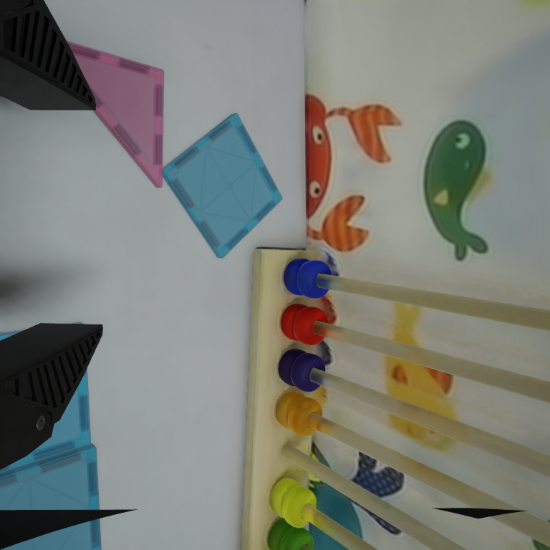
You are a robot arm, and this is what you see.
- Determine the distance from the red bead at 304,321 to the orange bead at 295,419.
- 7.6 centimetres
- Is the yellow bead at 298,495 in excess of 50 centimetres from the lens? Answer yes or no.
- no
- Could you work out the distance between the yellow bead at 298,495 and the dark blue bead at 304,367?
- 10.4 centimetres
- How far does the camera sit from the red bead at 304,321?
- 33.8 centimetres
